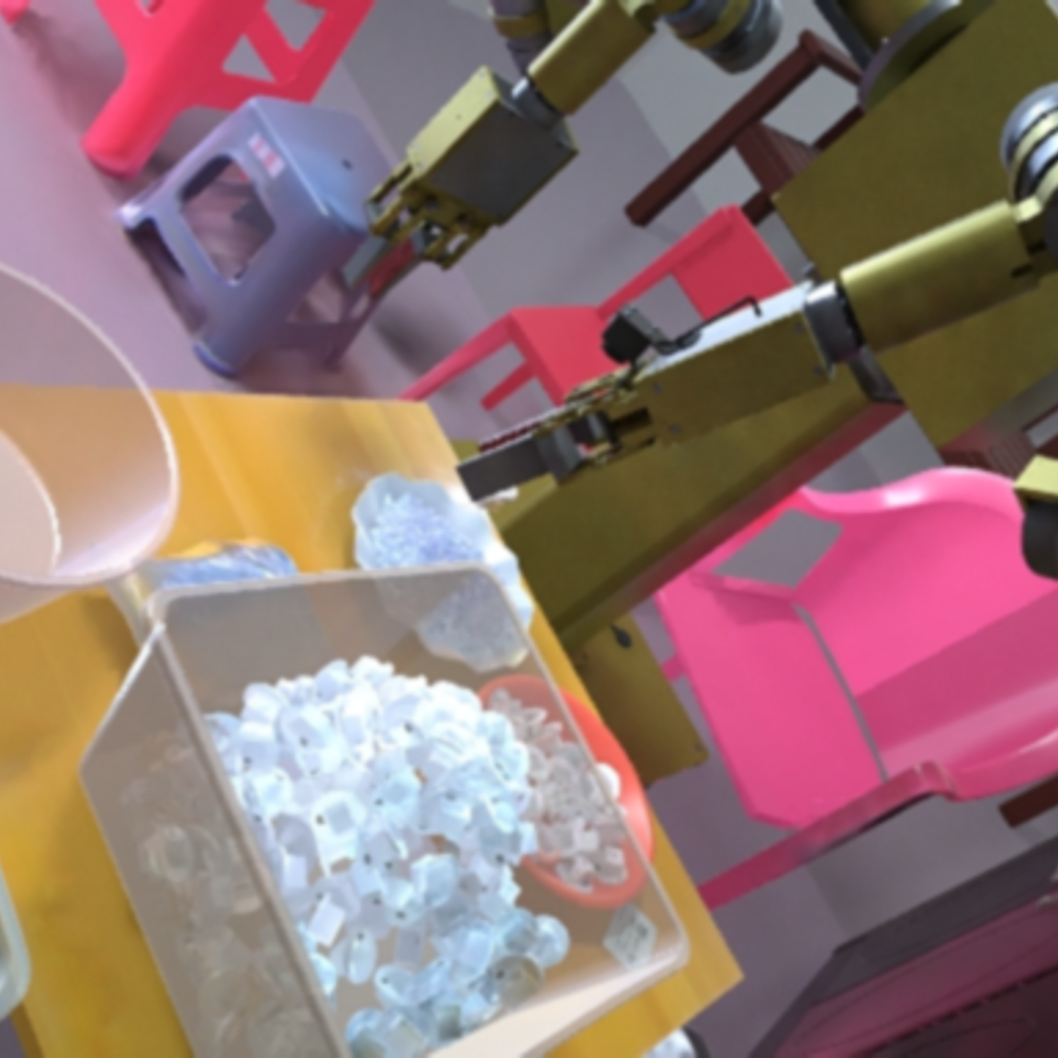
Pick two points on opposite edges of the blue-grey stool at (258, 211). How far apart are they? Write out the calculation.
Actual size ≈ 36.2 cm
Edges: (201, 143), (360, 332)
Apparent size = √((360 - 201)² + (332 - 143)²) = 247 px
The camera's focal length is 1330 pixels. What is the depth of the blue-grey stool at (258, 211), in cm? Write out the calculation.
Depth = focal length × actual size / apparent size = 1330 × 36.2 / 247 = 194.9 cm
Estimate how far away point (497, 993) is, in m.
0.84
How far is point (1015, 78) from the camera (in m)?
1.15
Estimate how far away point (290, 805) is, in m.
0.83
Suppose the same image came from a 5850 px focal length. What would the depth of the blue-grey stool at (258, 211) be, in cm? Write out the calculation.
Depth = focal length × actual size / apparent size = 5850 × 36.2 / 247 = 857.4 cm
